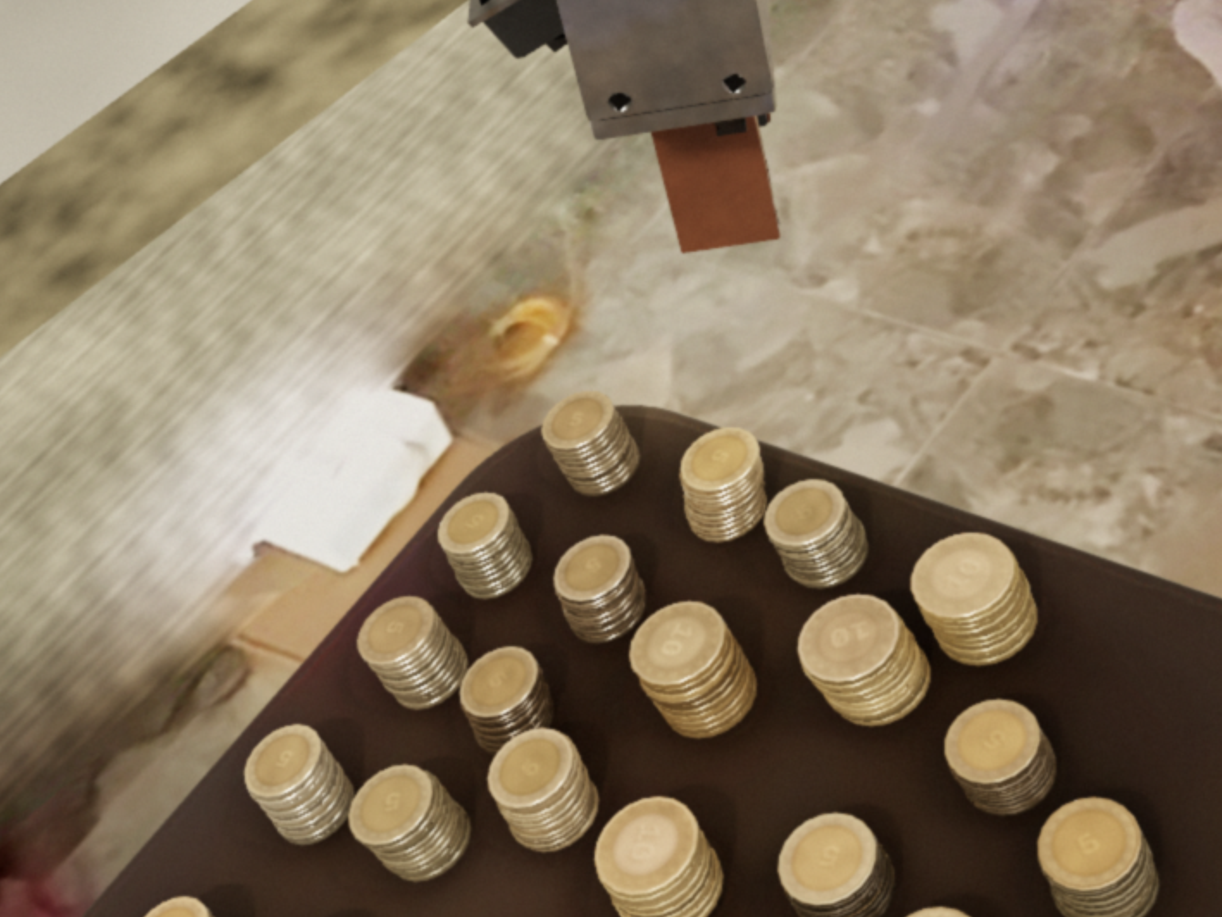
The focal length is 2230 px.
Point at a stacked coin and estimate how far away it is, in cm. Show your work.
Position in the image: (1097, 852)
Opposite edges: (1038, 844), (1142, 844)
Span in pixels = 1142 − 1038 = 104 px
True span ≈ 2.4 cm
Distance from the camera = focal length × true span ÷ span in pixels = 2230 × 2.4 ÷ 104 = 51.5 cm
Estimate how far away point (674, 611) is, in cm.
60.1
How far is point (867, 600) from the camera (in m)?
0.582
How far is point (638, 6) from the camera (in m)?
0.496
